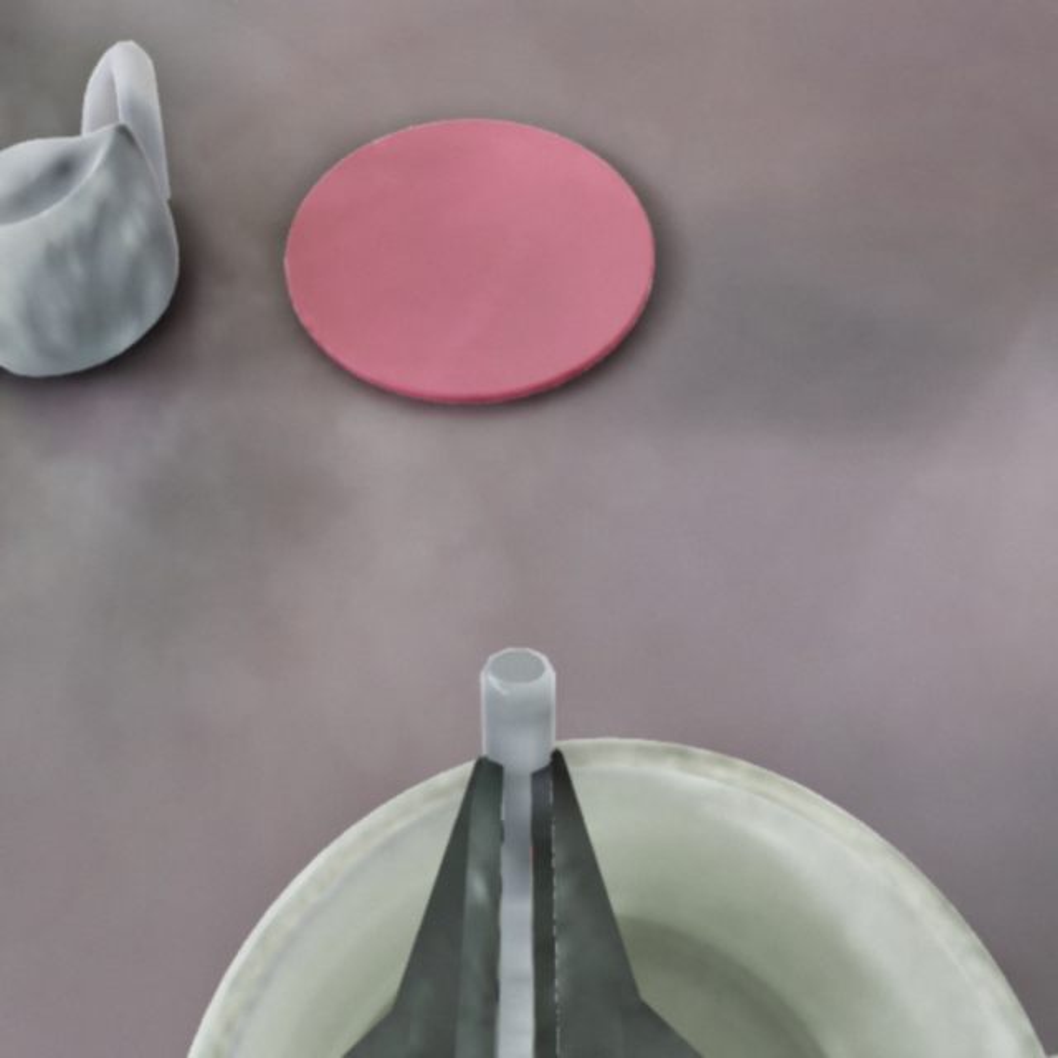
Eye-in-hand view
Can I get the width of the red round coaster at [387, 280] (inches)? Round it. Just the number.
4

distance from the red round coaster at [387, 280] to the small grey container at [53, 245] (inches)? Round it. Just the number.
3

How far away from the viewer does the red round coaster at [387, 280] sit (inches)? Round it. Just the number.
12

